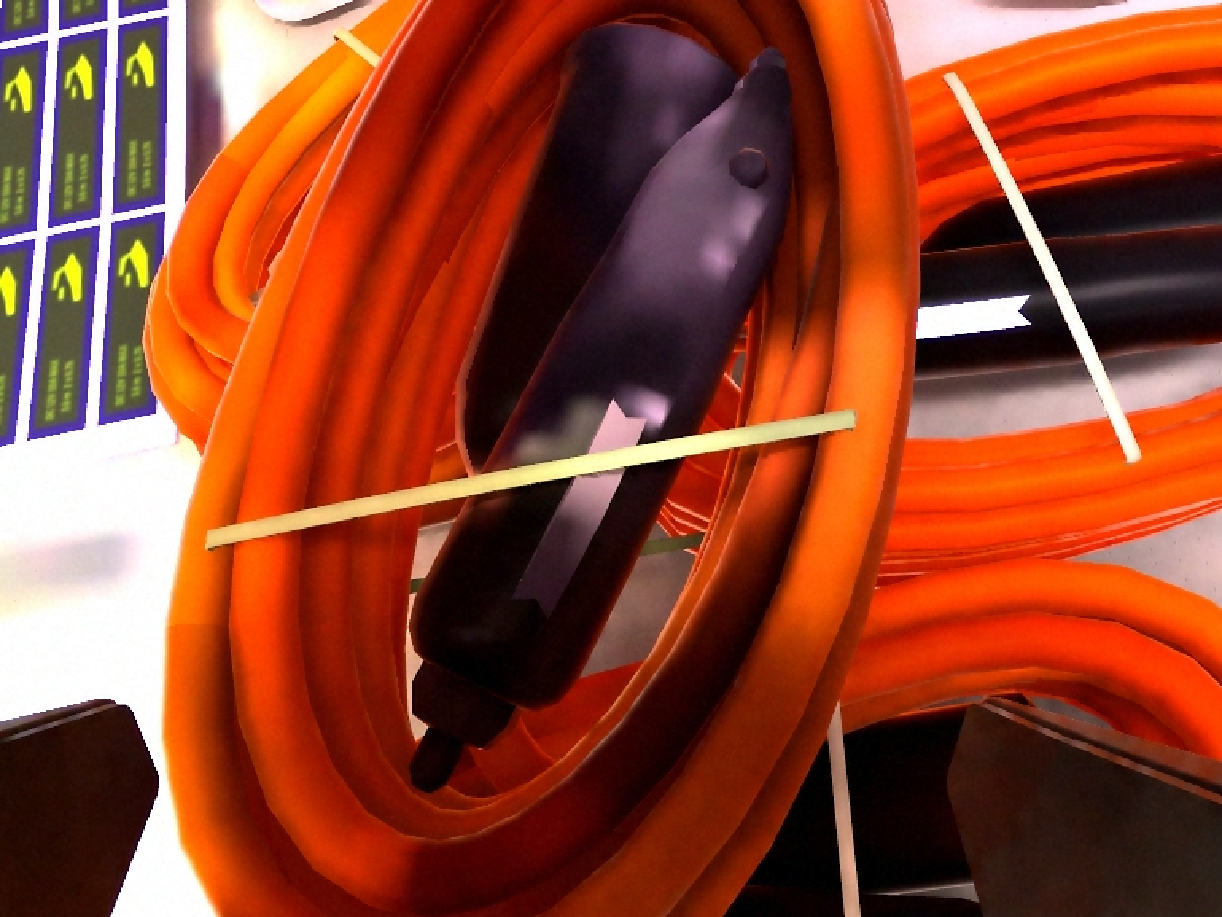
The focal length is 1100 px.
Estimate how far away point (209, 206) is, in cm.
18.2
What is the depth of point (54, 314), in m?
0.230
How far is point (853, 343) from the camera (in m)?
0.116
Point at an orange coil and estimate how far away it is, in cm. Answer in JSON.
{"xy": [621, 328], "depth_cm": 12.2}
